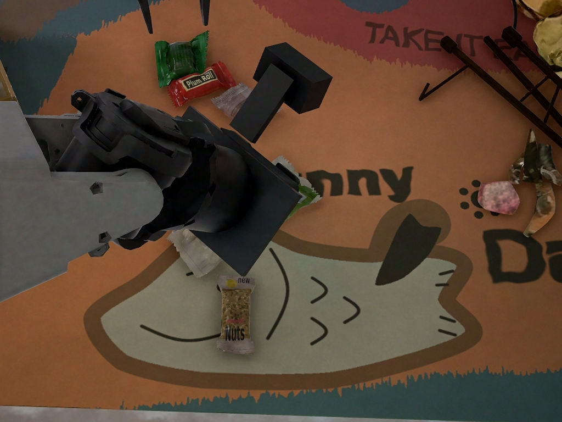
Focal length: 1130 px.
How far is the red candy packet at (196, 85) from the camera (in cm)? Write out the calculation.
Real size ≈ 6.2 cm
Endpoints: (171, 97), (229, 72)
Size in pixels = √((229 − 171)² + (97 − 72)²) = 63 px
Distance from the camera = focal length × real size / size in pixels = 1130 × 6.2 / 63 = 111.2 cm
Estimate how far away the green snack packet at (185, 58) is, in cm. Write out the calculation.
Real size ≈ 5.0 cm
Endpoints: (156, 65), (207, 54)
Size in pixels = √((207 − 156)² + (65 − 54)²) = 52 px
Distance from the camera = focal length × real size / size in pixels = 1130 × 5.0 / 52 = 108.7 cm
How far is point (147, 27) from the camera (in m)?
1.047
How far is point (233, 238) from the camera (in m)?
0.733
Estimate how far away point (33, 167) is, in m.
0.567
